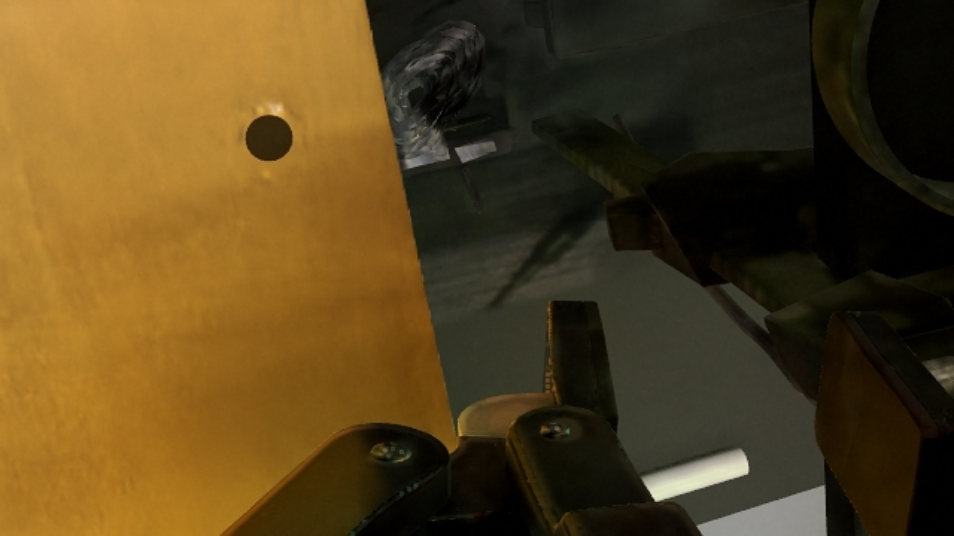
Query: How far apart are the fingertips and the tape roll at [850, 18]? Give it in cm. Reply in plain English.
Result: Something like 10.5 centimetres.
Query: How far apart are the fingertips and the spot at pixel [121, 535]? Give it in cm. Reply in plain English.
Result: Something like 13.9 centimetres.
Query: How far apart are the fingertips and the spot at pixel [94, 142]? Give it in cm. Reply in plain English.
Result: Something like 12.1 centimetres.
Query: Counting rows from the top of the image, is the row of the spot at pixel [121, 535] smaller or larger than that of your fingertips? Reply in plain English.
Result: The row number is larger for the spot at pixel [121, 535].
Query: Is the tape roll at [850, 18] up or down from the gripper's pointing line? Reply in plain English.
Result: It's up in the gripper's frame.
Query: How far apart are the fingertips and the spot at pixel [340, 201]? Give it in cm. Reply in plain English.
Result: Something like 9.0 centimetres.
